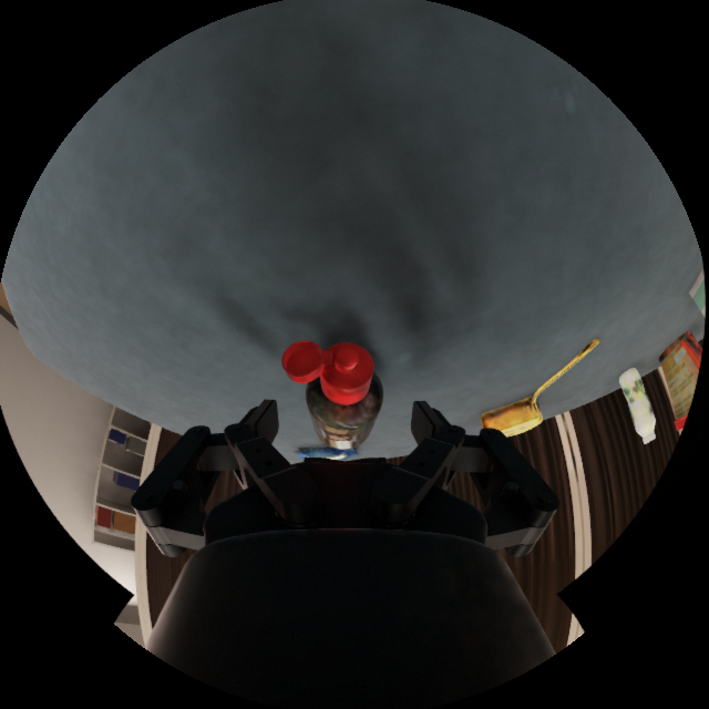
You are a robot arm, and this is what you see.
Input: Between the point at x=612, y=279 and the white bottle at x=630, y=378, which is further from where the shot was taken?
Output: The white bottle at x=630, y=378
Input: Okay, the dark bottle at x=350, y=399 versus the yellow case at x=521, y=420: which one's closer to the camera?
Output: The dark bottle
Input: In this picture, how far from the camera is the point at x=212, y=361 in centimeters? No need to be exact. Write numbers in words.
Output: Seventeen centimetres
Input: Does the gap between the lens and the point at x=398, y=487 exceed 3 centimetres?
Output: Yes
